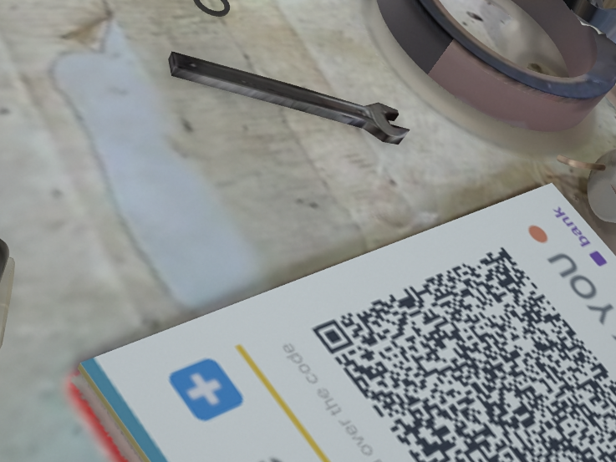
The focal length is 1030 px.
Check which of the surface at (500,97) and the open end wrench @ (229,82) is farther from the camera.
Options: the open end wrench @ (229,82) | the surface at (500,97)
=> the surface at (500,97)
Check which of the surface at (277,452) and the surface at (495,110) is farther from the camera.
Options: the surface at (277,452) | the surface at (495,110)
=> the surface at (495,110)
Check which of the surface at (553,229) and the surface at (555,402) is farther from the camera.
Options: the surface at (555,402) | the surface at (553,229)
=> the surface at (553,229)
